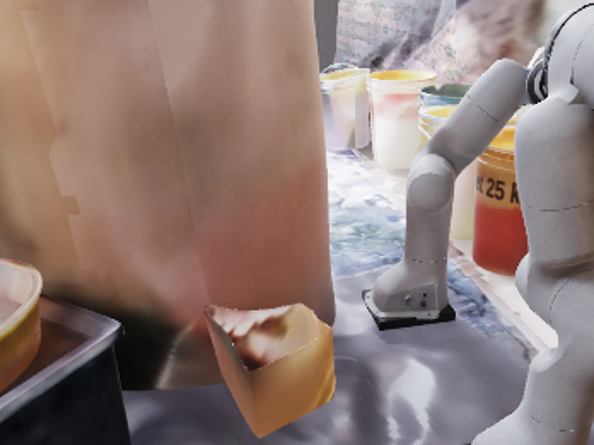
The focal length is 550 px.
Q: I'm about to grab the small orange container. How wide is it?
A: 23.5 cm.
